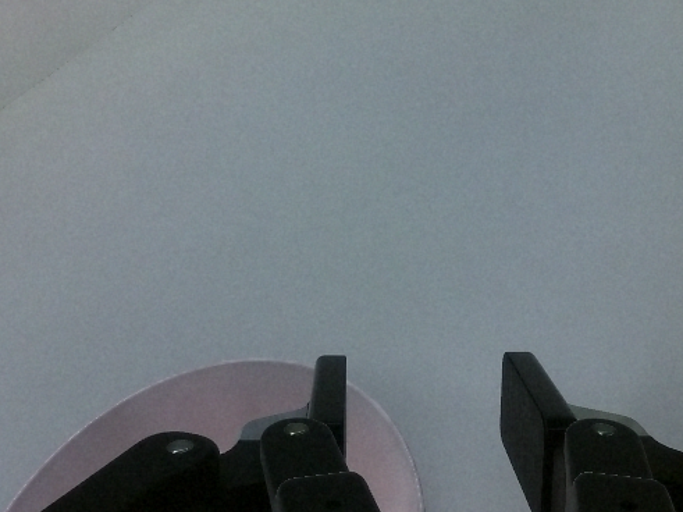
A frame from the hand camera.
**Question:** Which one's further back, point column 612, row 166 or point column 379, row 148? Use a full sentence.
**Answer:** Between point column 379, row 148 and point column 612, row 166, the one that lies farther from the camera is point column 379, row 148.

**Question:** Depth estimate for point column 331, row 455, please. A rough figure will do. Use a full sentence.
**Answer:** From the viewpoint of this photo, point column 331, row 455 is 11 cm away.

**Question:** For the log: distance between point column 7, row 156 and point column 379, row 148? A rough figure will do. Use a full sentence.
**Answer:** The distance from point column 7, row 156 to point column 379, row 148 is 29 cm.

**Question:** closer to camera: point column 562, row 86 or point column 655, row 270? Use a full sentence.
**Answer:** Weighing point column 562, row 86 against point column 655, row 270 for camera distance, the nearer is point column 655, row 270.

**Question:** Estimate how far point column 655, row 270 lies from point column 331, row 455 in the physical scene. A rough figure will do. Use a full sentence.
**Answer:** The straight-line distance between point column 331, row 455 and point column 655, row 270 is 20 cm.

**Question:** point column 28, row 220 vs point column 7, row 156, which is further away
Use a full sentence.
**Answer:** Out of point column 28, row 220 and point column 7, row 156, the one further from the camera is point column 7, row 156.

